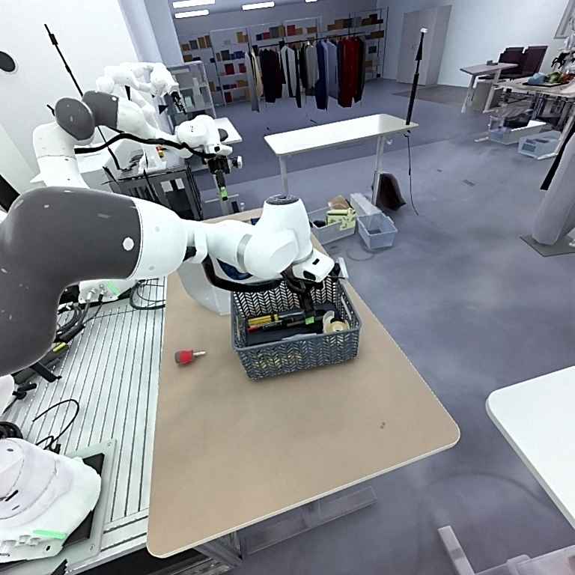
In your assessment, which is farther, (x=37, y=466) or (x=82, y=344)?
(x=82, y=344)

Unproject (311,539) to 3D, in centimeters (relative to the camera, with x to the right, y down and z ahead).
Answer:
(9.7, 100.8, 114.8)

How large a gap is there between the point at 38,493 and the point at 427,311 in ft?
6.748

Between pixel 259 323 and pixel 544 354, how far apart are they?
5.849ft

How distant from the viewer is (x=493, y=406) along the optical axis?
0.597 metres

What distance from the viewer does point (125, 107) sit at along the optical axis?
1.046 metres

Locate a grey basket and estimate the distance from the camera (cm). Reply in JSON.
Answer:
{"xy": [317, 358], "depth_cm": 68.8}

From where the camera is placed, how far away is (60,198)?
29.9cm

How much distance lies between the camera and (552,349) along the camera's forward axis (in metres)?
1.667

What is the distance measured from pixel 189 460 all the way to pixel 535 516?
4.617 ft

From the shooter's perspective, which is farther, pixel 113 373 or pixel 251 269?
pixel 113 373

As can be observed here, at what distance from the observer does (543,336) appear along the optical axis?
1738 millimetres

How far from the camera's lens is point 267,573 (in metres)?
1.089

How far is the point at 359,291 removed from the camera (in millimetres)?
2214

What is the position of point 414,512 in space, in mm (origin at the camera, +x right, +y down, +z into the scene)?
(521, 923, 1177)

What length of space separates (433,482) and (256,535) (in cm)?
77.7

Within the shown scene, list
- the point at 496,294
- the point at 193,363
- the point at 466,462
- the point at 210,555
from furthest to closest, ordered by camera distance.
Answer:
the point at 496,294
the point at 466,462
the point at 210,555
the point at 193,363

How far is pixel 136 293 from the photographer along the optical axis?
4.012 feet
